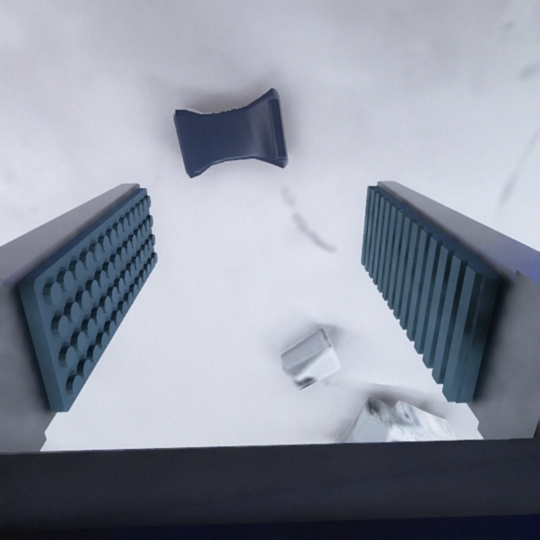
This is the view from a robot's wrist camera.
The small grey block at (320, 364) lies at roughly 163 millimeters from the camera.
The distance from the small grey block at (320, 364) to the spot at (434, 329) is 99 millimeters.
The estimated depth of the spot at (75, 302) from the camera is 63 millimeters.
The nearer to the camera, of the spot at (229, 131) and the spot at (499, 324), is the spot at (499, 324).
